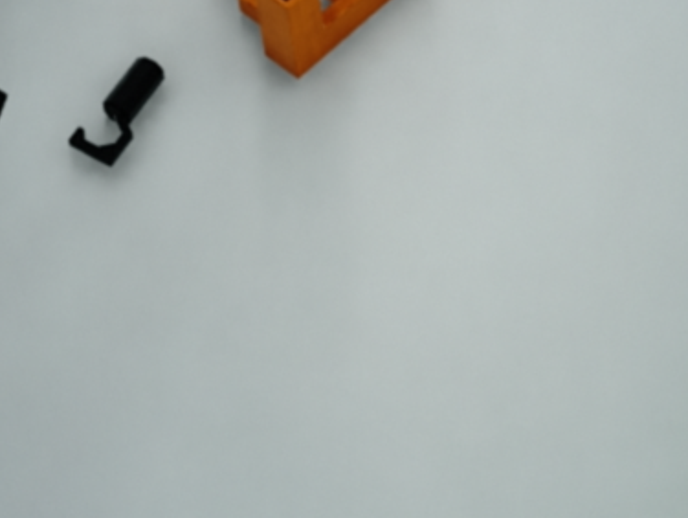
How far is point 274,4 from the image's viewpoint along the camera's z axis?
890 mm

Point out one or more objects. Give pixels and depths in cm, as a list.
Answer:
- small black hook (122, 94): 90.4 cm

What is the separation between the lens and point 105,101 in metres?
0.905

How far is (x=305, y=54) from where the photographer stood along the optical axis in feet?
2.992

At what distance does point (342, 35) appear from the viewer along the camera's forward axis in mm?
924

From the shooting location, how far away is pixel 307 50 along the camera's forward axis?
91.1cm

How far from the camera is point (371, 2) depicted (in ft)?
3.040

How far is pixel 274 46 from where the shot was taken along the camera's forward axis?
91.5cm
